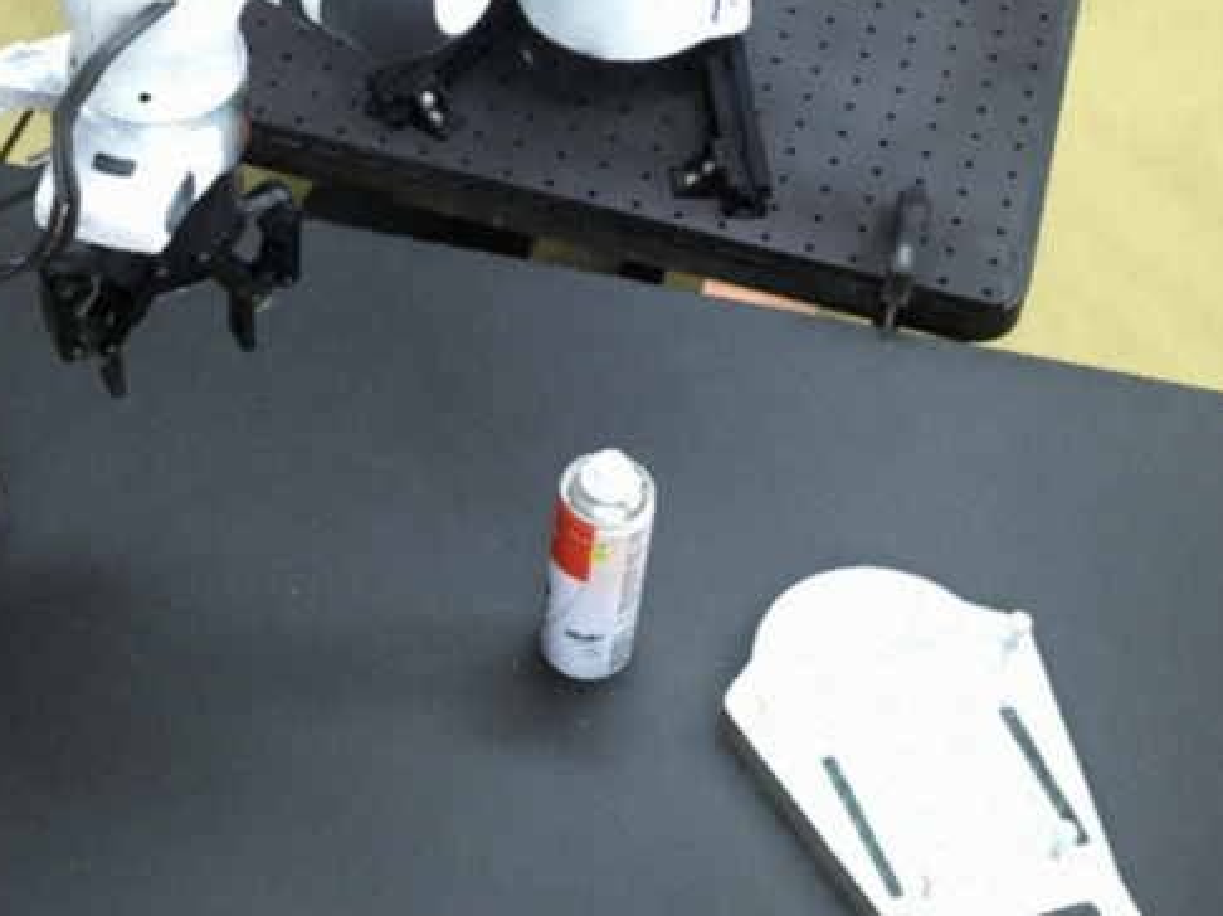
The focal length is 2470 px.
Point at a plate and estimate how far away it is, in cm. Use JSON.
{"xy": [942, 859], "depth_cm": 131.7}
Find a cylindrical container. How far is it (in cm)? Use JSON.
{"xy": [615, 519], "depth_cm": 131.9}
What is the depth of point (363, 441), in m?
1.533
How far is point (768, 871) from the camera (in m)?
1.330
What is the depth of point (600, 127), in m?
1.722
